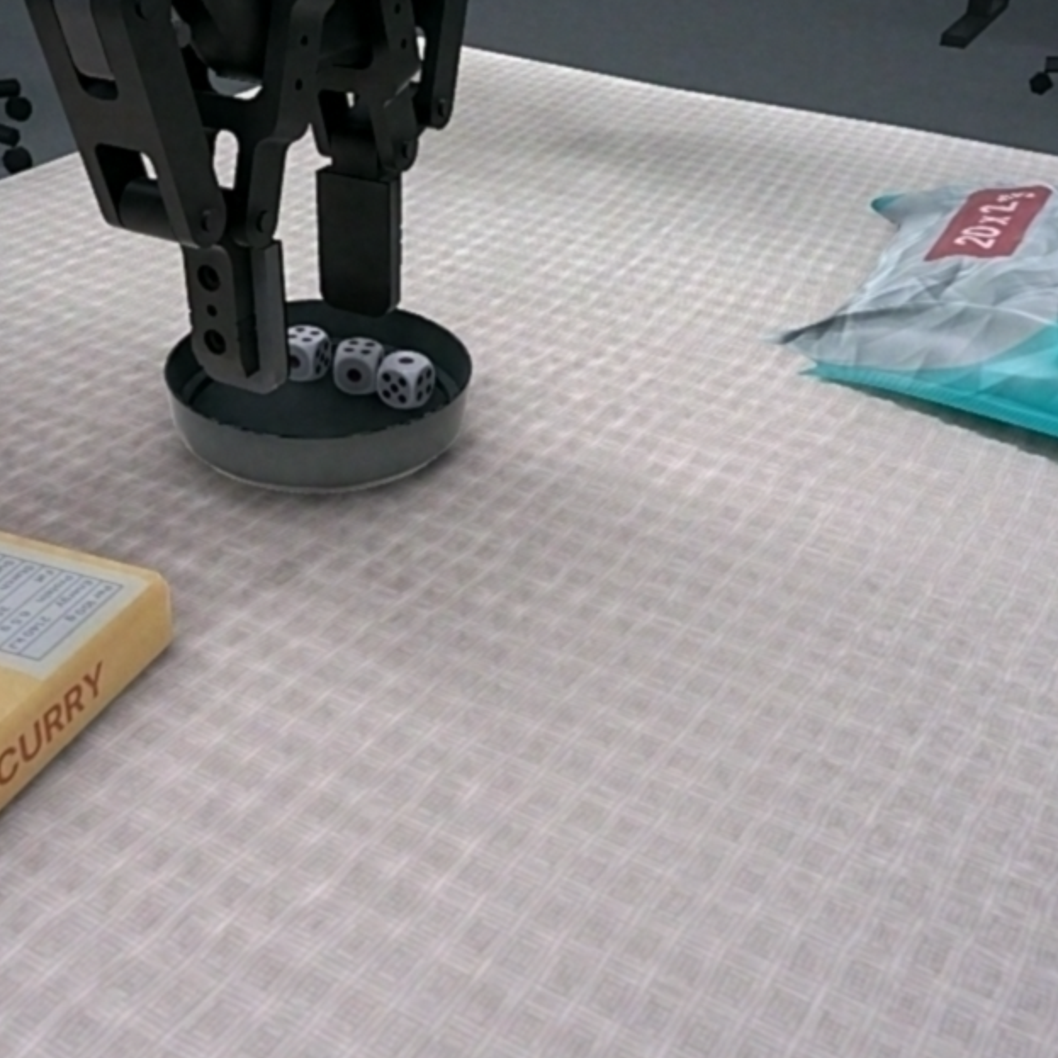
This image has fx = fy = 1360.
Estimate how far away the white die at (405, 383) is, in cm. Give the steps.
Physical size ≈ 1.6 cm
Endpoints: (405, 351), (405, 408)
Size in the image = 408 - 351 = 57 px
Distance = focal length * physical size / size in the image = 1360 * 1.6 / 57 = 38.2 cm
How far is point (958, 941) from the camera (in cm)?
22.6
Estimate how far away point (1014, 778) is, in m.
0.259
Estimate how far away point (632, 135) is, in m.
0.607
